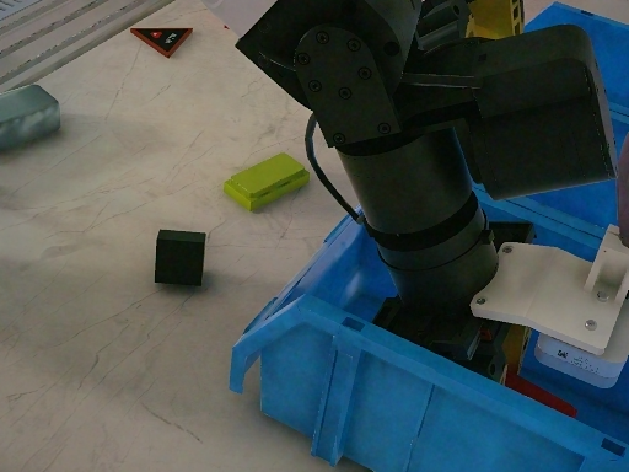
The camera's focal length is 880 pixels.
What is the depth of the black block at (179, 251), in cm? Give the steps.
Actual size ≈ 3.6 cm
Endpoints: (177, 283), (181, 231)
Size in the image = √((181 - 177)² + (283 - 231)²) = 52 px
Depth = focal length · actual size / size in the image = 880 · 3.6 / 52 = 60.9 cm
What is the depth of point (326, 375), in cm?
46.4
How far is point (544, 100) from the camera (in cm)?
38.4
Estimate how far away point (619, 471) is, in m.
0.40
